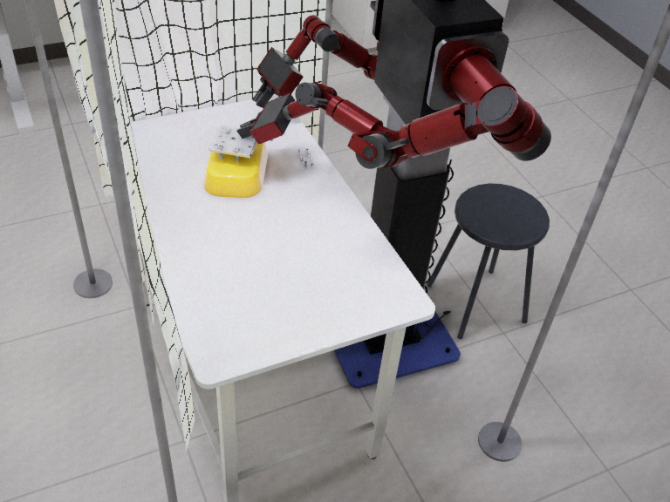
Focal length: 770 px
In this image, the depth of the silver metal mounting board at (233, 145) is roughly 212 cm.
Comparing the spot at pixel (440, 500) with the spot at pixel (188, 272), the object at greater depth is the spot at pixel (440, 500).
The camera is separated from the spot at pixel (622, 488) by 240 cm.
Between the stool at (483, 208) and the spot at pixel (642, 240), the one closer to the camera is the stool at (483, 208).
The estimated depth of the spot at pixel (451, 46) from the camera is 177 cm.
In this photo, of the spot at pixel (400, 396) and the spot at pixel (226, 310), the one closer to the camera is the spot at pixel (226, 310).
